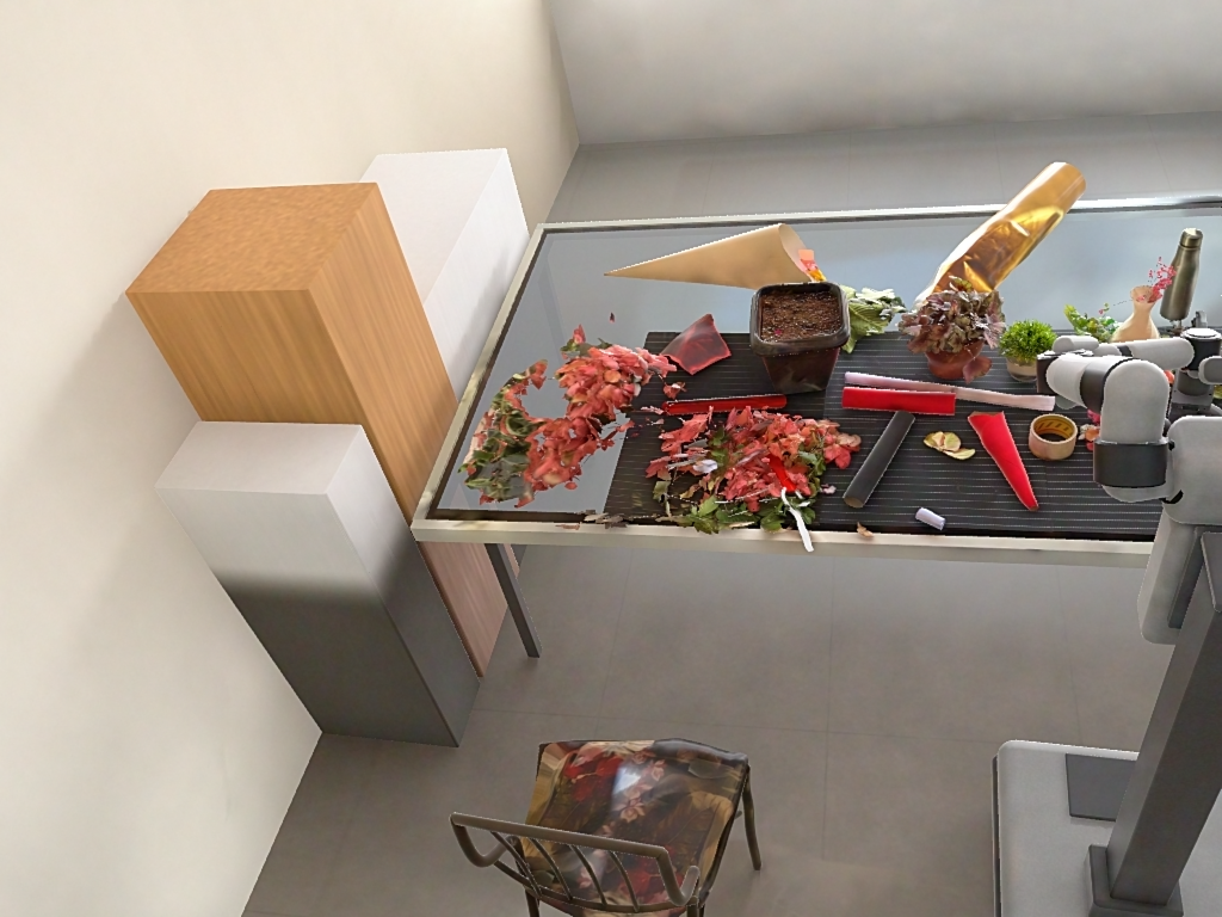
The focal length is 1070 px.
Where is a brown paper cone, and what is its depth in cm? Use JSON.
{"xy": [744, 260], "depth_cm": 260.6}
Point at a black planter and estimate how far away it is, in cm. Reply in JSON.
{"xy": [779, 324], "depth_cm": 233.5}
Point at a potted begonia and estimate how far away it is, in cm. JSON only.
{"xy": [970, 324], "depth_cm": 228.5}
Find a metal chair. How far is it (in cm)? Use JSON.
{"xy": [578, 826], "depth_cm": 212.7}
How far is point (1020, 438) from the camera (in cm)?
219.3
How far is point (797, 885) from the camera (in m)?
2.461
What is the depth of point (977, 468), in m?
2.156
